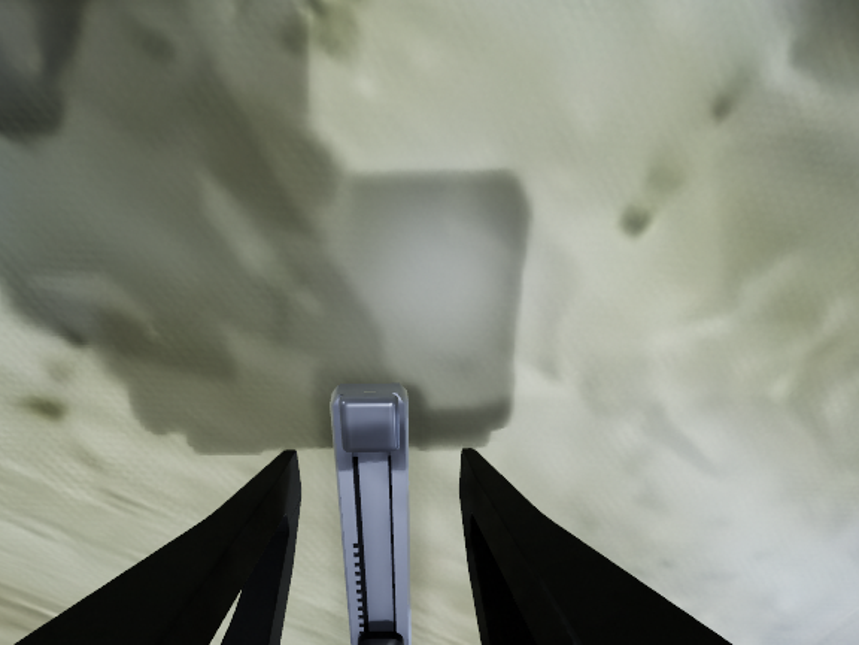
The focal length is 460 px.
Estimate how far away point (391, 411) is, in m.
0.12
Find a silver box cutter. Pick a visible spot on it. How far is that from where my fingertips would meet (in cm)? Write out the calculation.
Where the fingertips would meet: at (379, 469), depth ≈ 11.3 cm
Silver box cutter: at (358, 433), depth ≈ 12.5 cm
Ahead = object depth - fingertip depth = 12.5 - 11.3 = 1.2 cm
Right of the fingertips ≈ -0.6 cm
Down from the fingertips ≈ -0.6 cm
Distance = √(ahead² + right² + down²) = √(1.2² + (-0.6)² + (-0.6)²) = 1.5 cm
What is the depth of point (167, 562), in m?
0.06
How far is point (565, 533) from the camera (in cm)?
6.9
